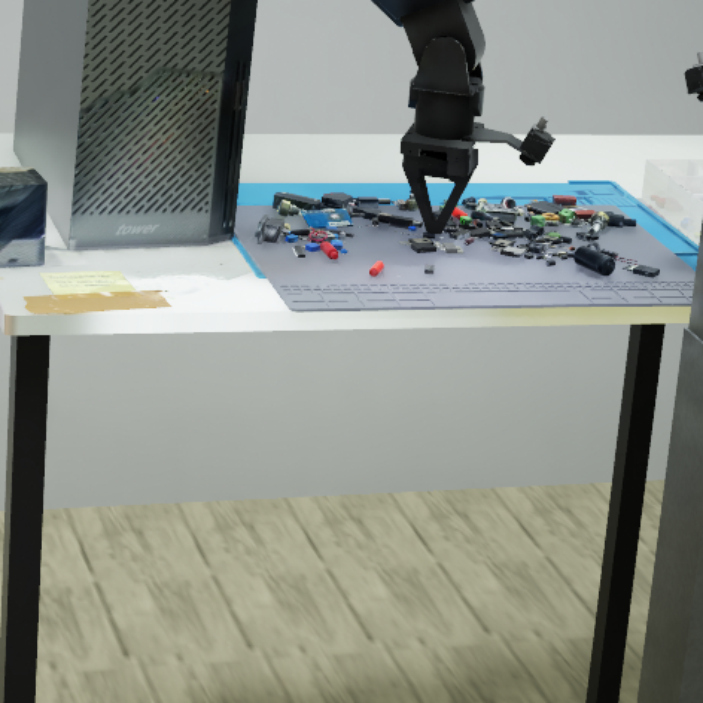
Point (x=91, y=578) appears at a camera distance of 3.66 m.
The camera sees point (x=431, y=346) at a depth of 3.98 m.
Straight-line distance, point (x=79, y=563) to point (x=270, y=121): 0.70 m.
The Euclidean distance from point (x=91, y=578) to point (x=471, y=600) measures 0.54 m.
From where the picture was taken, point (x=270, y=121) is about 3.77 m away.
Looking through the camera, point (x=81, y=659) is about 3.42 m away.
The z-distance from the camera to point (x=155, y=603) is 3.60 m.
Point (x=471, y=600) has a depth from the camera of 3.69 m.
